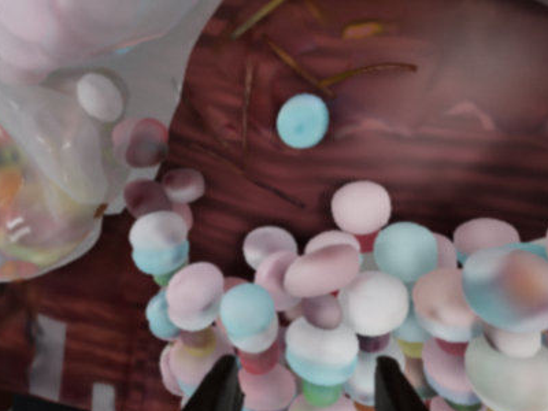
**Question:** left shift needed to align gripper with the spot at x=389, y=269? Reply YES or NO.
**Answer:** NO.

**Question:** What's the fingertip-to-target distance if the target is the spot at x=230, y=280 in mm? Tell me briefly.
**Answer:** Estimated at 110 mm.

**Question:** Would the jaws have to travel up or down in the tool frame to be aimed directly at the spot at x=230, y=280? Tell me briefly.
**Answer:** It's down in the gripper's frame.

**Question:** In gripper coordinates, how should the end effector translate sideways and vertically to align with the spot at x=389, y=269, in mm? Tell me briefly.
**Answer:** Move 38 mm right and 11 mm down.

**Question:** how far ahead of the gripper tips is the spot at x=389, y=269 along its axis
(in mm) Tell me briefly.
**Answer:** Approximately 59 mm.

